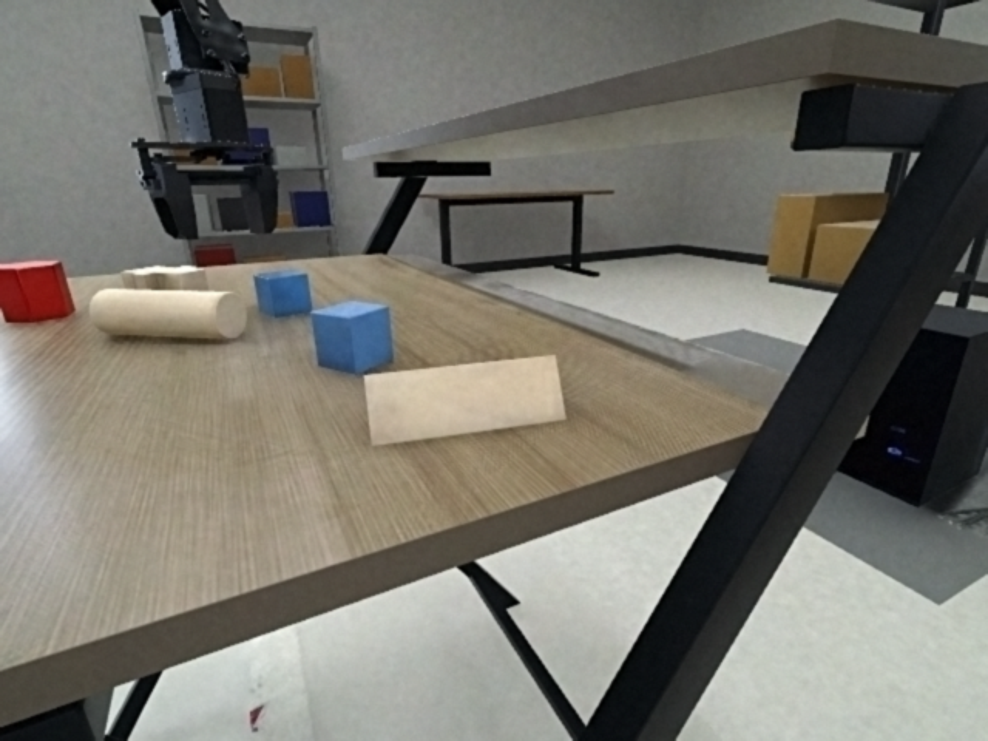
Prompt: What's the biggest dimension of the cream triangular block seen at (417,406)? Answer in mm.
Response: 79

Prompt: Tell me how wide the cream triangular block seen at (417,406) is. Answer in mm.
Response: 28

Prompt: Before I do anything, I need to know how wide the blue cube seen at (275,292) is. Answer in mm.
Response: 42

